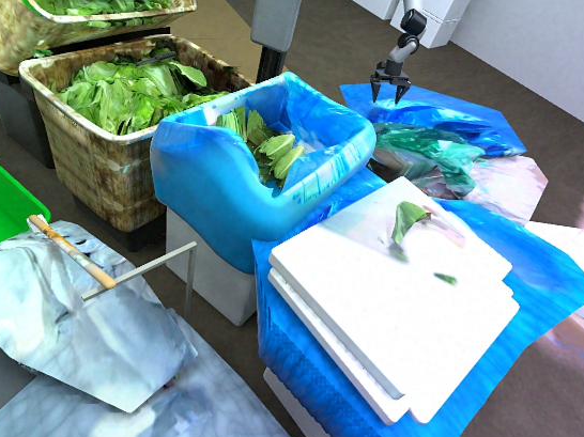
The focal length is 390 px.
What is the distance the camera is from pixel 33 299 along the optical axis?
40.38 inches

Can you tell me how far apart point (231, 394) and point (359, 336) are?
0.442 metres

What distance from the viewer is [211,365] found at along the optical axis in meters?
1.083

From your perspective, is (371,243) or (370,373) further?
(371,243)

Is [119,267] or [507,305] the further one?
[119,267]

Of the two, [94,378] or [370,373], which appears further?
[94,378]

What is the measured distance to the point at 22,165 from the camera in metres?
1.759

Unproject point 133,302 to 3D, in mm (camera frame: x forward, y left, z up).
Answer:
(1089, 444, -237)

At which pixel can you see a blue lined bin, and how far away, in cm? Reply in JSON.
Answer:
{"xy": [187, 177], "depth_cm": 107.0}

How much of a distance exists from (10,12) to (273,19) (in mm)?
899

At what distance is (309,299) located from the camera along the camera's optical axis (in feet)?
2.833

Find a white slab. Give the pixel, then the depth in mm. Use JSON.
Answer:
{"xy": [385, 302], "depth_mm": 884}

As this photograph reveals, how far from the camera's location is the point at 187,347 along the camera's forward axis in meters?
1.034

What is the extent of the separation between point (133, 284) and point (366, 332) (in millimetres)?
691

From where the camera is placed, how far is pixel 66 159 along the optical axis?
1.352 m

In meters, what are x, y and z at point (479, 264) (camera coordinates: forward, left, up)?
(1.047, -0.517, -0.126)

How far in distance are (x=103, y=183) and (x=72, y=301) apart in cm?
40.9

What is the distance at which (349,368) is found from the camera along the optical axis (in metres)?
0.806

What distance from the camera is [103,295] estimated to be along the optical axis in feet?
3.573
